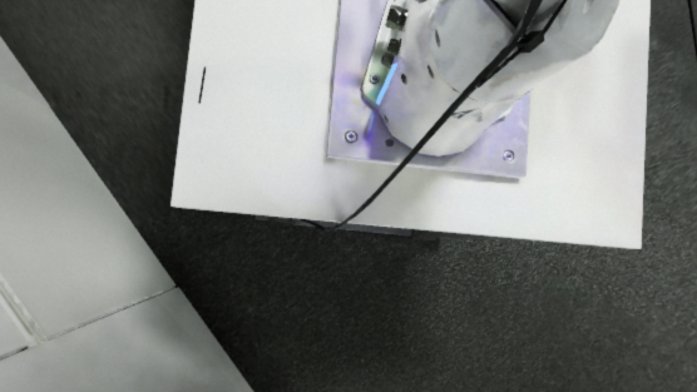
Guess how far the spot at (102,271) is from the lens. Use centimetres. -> 73.0 cm
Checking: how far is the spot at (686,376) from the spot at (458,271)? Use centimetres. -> 89.9 cm
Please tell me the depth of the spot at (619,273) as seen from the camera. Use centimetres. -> 129.0 cm
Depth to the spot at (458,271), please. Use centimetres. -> 122.9 cm
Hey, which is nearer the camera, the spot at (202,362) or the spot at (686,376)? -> The spot at (202,362)
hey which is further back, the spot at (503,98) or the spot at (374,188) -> The spot at (374,188)
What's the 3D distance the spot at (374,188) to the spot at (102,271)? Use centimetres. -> 59.8 cm
